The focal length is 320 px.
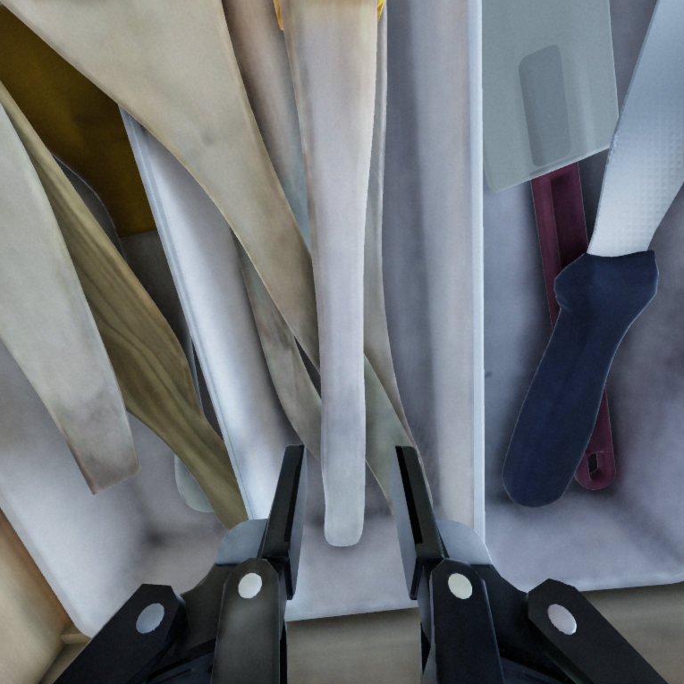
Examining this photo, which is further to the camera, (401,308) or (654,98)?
(401,308)

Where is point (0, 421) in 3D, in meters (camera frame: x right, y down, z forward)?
(-0.134, 0.031, 0.126)

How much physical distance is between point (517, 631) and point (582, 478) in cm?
14.0

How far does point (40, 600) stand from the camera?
6.06 inches

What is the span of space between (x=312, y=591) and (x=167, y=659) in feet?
0.369

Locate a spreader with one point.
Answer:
[560, 420]

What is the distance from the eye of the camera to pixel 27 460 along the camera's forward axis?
133 mm

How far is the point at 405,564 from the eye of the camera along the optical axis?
91 millimetres

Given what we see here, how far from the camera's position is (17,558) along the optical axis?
0.483ft

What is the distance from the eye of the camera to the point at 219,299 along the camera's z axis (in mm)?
118

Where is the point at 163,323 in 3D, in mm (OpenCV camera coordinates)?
(-67, -7, 120)

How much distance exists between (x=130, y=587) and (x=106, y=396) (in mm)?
132

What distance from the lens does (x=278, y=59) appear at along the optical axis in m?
0.085

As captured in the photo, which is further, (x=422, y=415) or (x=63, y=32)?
(x=422, y=415)

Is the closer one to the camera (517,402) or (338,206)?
(338,206)

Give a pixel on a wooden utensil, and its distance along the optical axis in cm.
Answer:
[71, 372], 10.1 cm

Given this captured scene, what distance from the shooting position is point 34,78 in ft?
0.364

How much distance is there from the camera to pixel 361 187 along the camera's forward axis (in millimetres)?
85

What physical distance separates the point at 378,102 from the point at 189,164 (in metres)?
0.055
